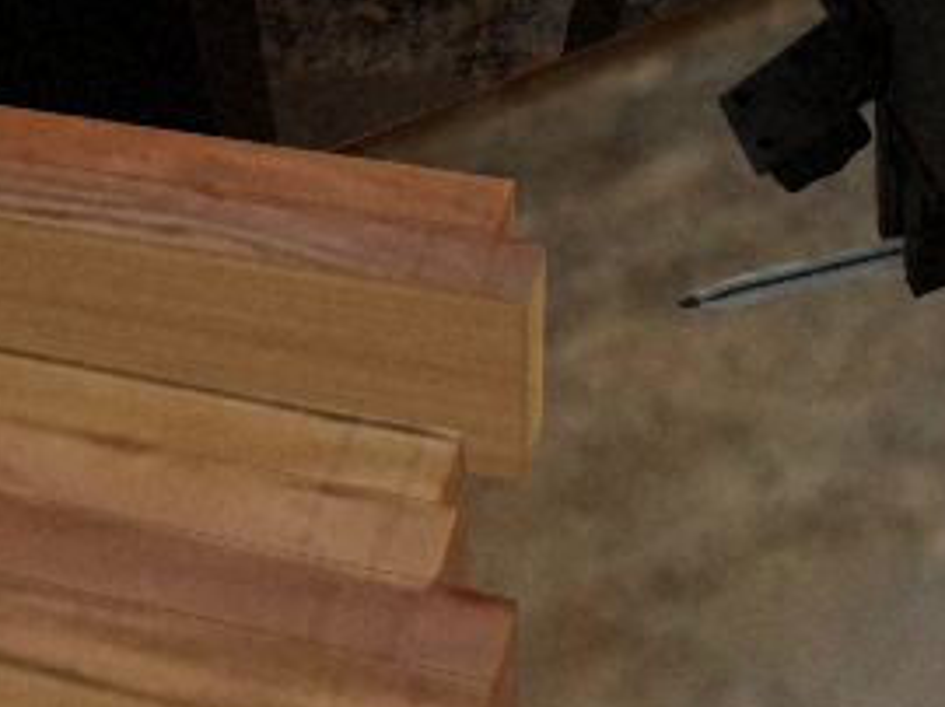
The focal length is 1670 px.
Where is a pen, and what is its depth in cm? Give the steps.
Pixel: (831, 264)
Edge pixels: (679, 305), (902, 251)
Size in pixels = √((902 − 679)² + (305 − 251)²) = 229 px
Real size ≈ 6.3 cm
Distance = focal length × real size ÷ size in pixels = 1670 × 6.3 ÷ 229 = 45.9 cm
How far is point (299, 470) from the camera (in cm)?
39.4
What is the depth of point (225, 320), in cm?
45.6
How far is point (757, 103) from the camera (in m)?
0.41
